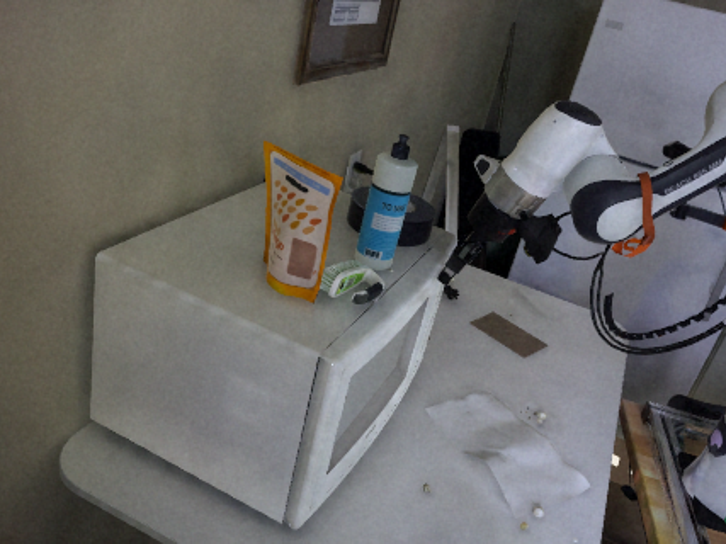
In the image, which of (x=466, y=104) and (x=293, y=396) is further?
(x=466, y=104)

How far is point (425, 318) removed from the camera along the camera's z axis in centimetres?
118.5

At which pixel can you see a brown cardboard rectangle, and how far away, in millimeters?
(510, 339), 1564 millimeters

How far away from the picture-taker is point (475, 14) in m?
2.340

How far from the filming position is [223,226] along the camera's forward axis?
3.487ft

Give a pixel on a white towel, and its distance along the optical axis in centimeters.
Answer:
(468, 424), 124.7 centimeters

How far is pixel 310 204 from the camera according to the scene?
85.1cm

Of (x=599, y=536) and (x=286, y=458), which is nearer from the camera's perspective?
(x=286, y=458)

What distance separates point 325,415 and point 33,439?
447 mm

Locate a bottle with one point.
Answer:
[385, 242]

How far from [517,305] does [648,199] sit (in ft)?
2.843

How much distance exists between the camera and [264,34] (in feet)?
3.737

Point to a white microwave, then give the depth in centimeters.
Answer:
[223, 393], 89.8 centimeters

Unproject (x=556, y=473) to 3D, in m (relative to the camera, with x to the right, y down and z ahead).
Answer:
(0.344, 0.358, 1.174)

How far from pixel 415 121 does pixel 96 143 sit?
141.3cm

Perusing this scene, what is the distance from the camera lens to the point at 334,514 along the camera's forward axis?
3.271ft

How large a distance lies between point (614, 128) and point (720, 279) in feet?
1.974

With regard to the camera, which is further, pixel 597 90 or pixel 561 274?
pixel 561 274

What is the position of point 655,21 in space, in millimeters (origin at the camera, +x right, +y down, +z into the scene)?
(891, -764, 2008)

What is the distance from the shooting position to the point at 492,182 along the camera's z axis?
3.291 feet

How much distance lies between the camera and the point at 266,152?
89.8cm
